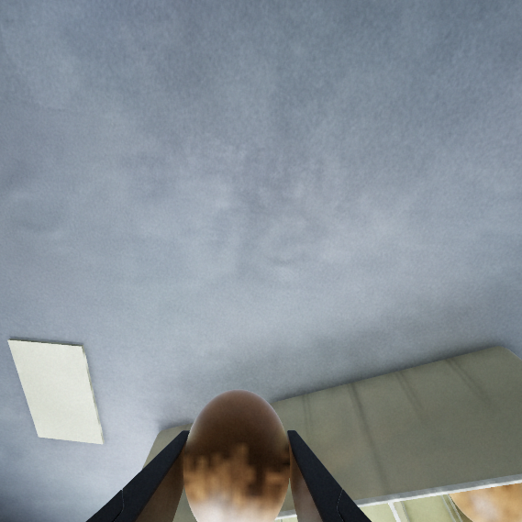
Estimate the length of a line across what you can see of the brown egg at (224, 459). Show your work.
Actual span ≈ 4.0 cm
Edges: (183, 459), (289, 459)
Apparent span = 289 - 183 = 106 px
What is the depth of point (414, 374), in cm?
16.7
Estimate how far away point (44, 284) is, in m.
0.18
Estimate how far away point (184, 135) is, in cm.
14.5
